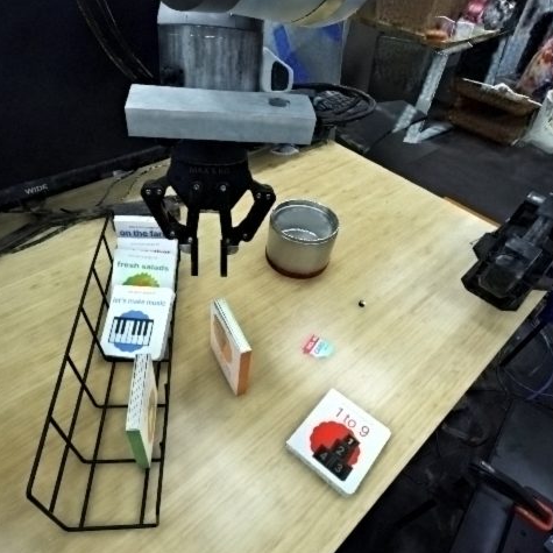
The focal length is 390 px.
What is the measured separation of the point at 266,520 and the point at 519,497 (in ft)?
1.01

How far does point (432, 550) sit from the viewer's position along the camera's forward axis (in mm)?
1063

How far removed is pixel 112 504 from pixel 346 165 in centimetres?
85.2

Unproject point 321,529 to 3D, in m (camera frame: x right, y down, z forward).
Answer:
(0.047, 0.267, 0.402)

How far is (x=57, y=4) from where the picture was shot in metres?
0.57

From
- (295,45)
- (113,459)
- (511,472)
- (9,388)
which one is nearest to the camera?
(113,459)

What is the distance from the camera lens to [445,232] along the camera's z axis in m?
0.83

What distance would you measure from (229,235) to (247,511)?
294mm

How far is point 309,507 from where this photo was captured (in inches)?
16.38

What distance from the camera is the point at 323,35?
1153 mm

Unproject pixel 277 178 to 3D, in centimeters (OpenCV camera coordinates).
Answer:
(-0.1, -22.0, 90.1)

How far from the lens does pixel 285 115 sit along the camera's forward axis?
28.1cm

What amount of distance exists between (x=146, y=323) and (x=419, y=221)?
0.60 meters

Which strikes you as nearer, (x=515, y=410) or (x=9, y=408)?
(x=9, y=408)

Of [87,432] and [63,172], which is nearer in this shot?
[87,432]

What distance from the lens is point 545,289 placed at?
73.0 cm

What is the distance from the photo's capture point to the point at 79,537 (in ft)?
1.20
